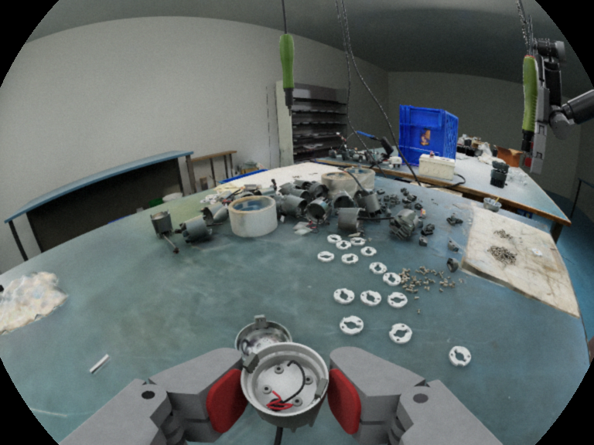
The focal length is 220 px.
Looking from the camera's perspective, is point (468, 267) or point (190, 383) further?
point (468, 267)

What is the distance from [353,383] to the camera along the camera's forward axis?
2.98 inches

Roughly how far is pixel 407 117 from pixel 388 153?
23.0 cm

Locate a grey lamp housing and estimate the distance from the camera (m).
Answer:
(288, 387), 0.097 m

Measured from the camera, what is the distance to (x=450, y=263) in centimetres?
28.9

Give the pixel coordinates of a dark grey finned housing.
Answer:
(500,176)

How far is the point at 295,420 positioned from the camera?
0.08 meters

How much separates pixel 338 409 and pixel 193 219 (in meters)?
0.38

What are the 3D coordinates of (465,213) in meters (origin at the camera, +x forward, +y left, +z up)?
(0.451, -0.422, 0.022)

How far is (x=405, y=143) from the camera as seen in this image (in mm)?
980

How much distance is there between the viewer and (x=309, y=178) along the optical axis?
2.379 ft

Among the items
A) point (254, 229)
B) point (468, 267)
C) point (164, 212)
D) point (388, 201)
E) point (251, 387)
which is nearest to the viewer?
point (251, 387)

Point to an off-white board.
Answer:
[530,277]

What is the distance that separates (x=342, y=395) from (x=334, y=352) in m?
0.03

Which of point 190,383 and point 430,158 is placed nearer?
point 190,383

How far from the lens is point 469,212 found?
454 millimetres

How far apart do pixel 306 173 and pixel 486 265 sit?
0.63 metres

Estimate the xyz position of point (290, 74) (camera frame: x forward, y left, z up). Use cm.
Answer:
(59.4, 2.0, 46.0)

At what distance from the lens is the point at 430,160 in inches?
31.28

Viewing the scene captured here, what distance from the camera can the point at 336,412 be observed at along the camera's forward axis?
8.2 cm

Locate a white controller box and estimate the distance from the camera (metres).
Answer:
(433,162), 0.788 metres
